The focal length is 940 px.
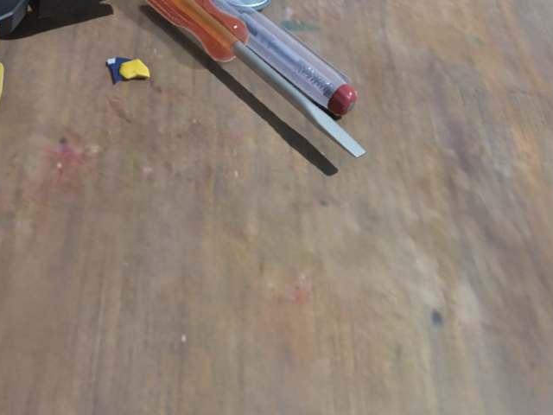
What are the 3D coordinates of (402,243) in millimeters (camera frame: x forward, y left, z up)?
(340, -45, -13)

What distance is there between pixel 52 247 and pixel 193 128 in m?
0.08

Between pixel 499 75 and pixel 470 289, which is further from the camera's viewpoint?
pixel 499 75

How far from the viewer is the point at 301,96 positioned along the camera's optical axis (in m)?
0.36

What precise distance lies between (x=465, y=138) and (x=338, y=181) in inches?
2.84

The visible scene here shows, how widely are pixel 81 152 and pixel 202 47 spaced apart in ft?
0.28

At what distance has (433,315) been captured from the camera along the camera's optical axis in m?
0.32

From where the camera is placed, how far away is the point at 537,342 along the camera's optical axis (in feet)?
1.07

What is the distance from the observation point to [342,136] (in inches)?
13.95

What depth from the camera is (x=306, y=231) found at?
331 mm

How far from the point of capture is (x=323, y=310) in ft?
1.01

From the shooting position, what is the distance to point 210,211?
1.063 feet

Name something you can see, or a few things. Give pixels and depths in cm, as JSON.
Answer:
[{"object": "orange handled screwdriver", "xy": [211, 28], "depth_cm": 37.0}]

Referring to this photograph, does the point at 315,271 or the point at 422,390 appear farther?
the point at 315,271

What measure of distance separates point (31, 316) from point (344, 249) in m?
0.11

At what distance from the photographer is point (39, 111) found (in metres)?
0.33

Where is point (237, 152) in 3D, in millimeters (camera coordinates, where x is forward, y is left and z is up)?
(348, 14, 20)
